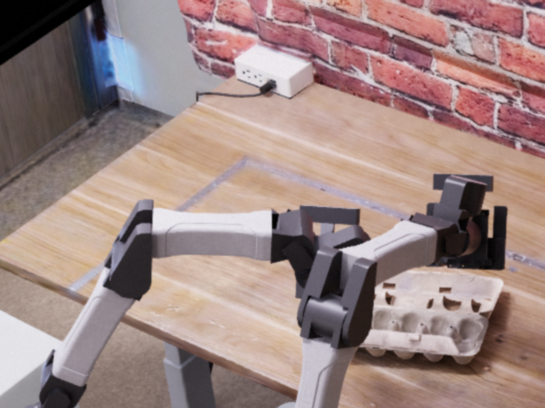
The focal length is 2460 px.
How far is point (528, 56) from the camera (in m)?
4.284
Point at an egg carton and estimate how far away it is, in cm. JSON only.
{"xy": [445, 336], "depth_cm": 391.4}
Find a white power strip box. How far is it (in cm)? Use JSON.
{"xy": [295, 74], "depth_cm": 464.3}
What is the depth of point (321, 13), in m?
4.608
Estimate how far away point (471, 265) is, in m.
3.841
